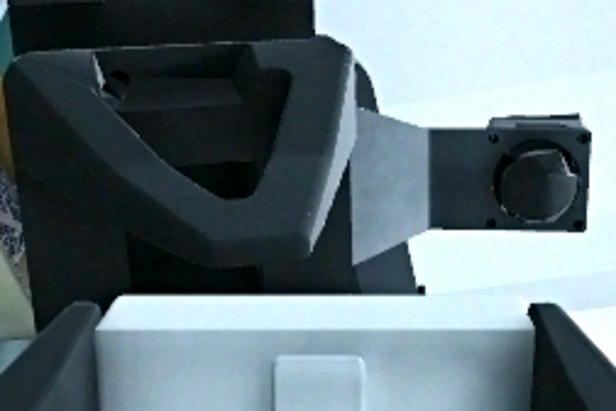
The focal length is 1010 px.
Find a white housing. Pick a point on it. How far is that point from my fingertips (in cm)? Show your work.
Where the fingertips would meet: at (314, 341), depth ≈ 11.4 cm
White housing: at (316, 395), depth ≈ 10.6 cm
Ahead = object depth - fingertip depth = 10.6 - 11.4 = -0.8 cm
Right of the fingertips ≈ 0.0 cm
Down from the fingertips ≈ 0.5 cm
Straight-line distance = √(ahead² + right² + down²) = √((-0.8)² + 0.0² + 0.5²) = 0.9 cm
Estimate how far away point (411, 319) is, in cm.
10.9
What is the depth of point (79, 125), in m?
0.167
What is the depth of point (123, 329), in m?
0.106
